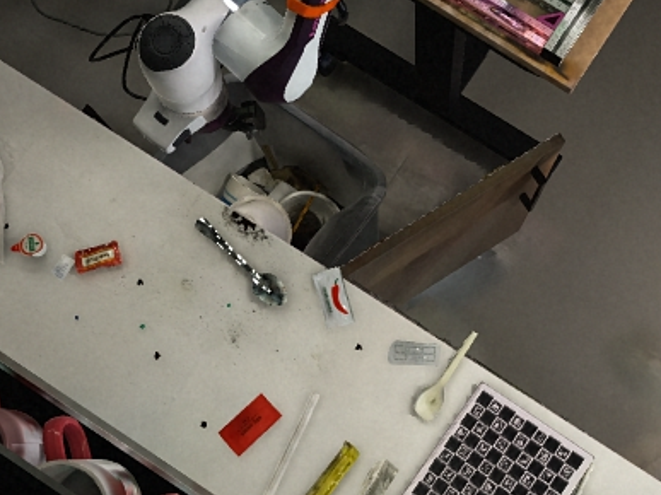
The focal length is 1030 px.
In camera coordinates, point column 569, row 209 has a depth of 2.44m.
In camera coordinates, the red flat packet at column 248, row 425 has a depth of 1.54m.
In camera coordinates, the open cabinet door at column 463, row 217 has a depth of 1.75m.
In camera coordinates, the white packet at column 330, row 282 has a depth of 1.57m.
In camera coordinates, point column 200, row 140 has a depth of 2.04m.
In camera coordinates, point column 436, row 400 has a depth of 1.53m.
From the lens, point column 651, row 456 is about 2.32m away.
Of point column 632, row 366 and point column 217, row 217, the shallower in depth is point column 217, row 217.
